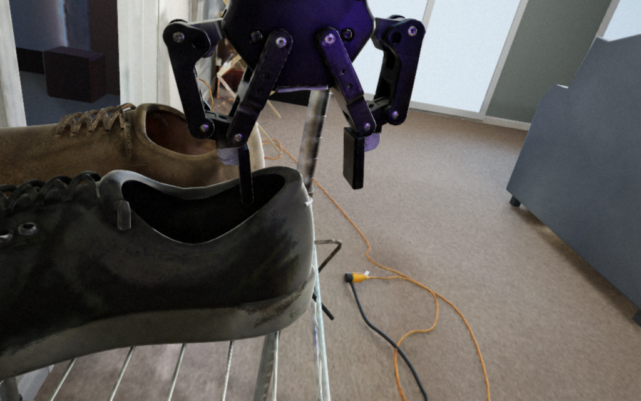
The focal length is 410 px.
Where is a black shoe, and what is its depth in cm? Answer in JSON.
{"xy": [155, 249], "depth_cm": 23.8}
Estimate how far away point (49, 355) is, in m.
0.230
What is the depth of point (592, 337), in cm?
129.6
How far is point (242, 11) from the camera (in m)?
0.204
